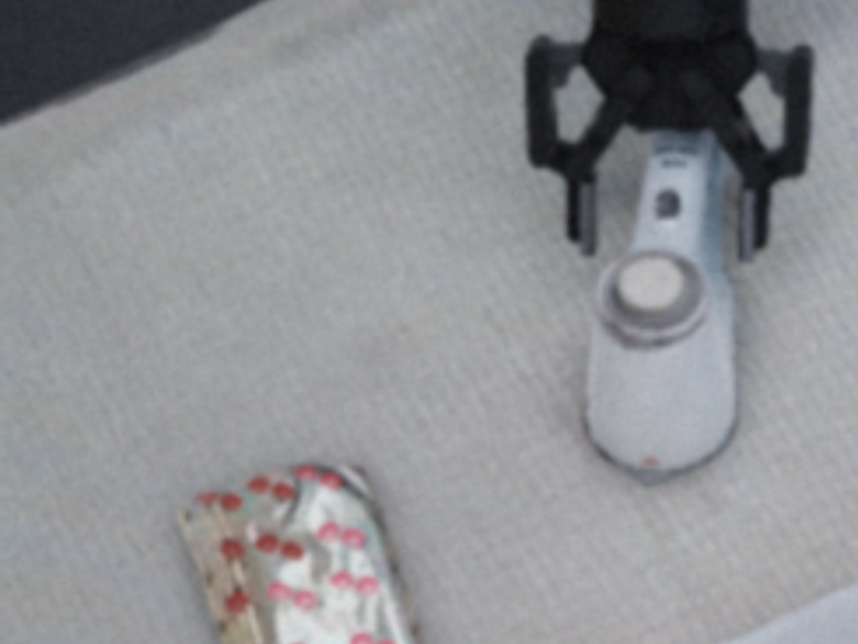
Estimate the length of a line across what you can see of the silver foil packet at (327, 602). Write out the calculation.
True size: about 8.9 cm
Edge pixels: (220, 636), (401, 579)
Size in the image = sqrt((401 - 220)^2 + (636 - 579)^2) = 190 px
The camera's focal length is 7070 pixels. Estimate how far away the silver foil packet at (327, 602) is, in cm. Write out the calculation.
Depth = focal length * true size / size in the image = 7070 * 8.9 / 190 = 331.2 cm
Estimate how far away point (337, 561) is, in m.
3.350
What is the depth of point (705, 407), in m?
3.372
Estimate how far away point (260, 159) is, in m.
3.508
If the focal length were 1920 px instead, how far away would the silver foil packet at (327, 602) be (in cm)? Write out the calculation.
Depth = focal length * true size / size in the image = 1920 * 8.9 / 190 = 89.9 cm
